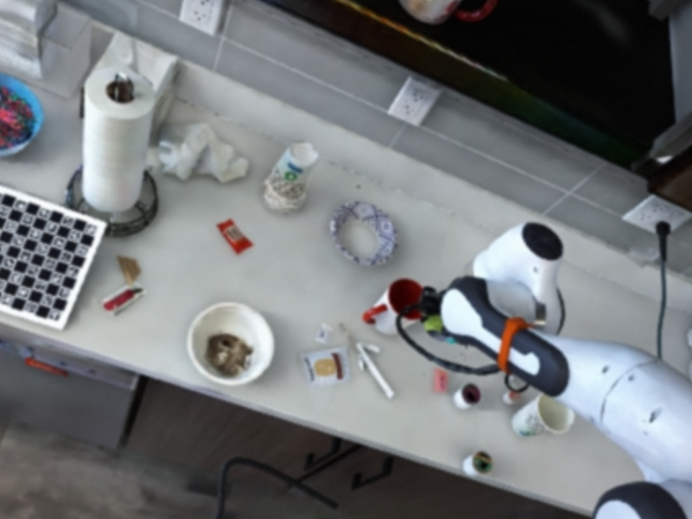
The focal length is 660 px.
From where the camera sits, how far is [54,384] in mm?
1380

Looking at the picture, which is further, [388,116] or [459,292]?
[388,116]

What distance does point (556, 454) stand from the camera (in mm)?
1386

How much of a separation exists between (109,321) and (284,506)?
41.10 inches

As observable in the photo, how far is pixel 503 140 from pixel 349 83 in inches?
13.35

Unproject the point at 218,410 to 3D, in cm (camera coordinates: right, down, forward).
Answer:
(-26.0, 31.2, 136.6)

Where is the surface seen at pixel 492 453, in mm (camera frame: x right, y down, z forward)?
(301, 397, 1336)

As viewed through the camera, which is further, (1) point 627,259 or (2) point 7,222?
(1) point 627,259

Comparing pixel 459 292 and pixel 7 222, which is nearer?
pixel 459 292

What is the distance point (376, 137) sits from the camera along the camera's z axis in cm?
144.1

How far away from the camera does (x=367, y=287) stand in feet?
4.623

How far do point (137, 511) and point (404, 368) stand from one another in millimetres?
981

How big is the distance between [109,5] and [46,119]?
0.828 ft

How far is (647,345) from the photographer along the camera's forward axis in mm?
1617

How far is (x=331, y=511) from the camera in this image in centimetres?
202.7

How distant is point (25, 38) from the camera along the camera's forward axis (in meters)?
1.262

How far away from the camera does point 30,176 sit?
4.139ft
